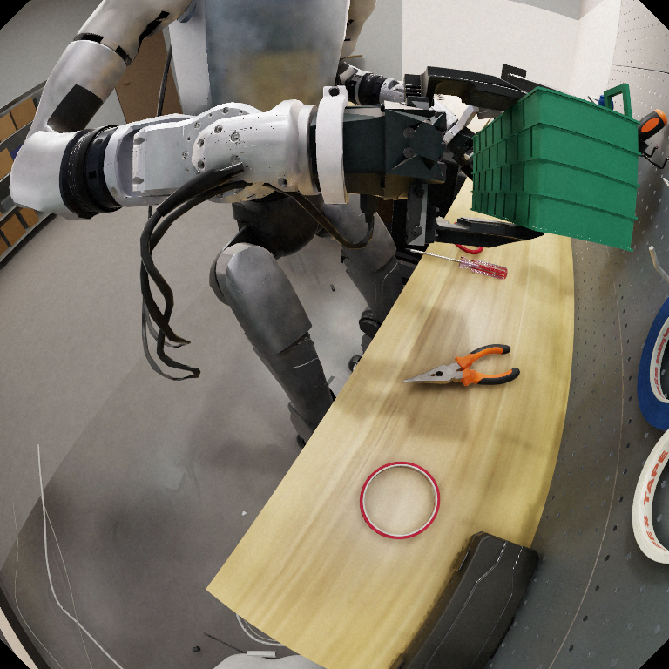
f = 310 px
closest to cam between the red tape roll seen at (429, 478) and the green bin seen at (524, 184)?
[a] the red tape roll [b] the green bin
b
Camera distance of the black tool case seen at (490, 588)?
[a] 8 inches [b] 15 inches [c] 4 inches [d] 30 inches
a
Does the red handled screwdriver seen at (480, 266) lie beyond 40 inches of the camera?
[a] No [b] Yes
a
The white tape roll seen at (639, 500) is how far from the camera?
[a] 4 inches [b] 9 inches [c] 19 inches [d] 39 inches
a
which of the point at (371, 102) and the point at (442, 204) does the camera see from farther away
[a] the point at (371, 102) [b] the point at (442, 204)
b
